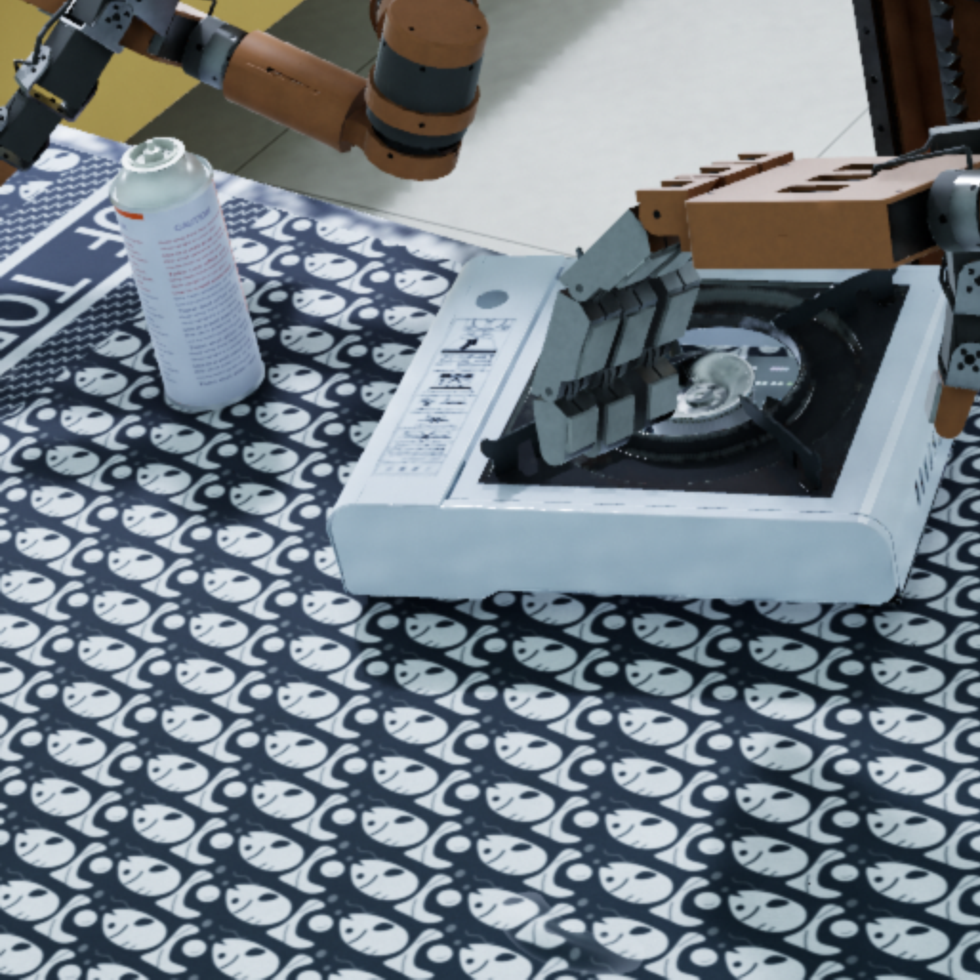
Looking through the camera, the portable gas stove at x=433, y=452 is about 2.3 meters away.
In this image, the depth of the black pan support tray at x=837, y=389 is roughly 2.3 meters.
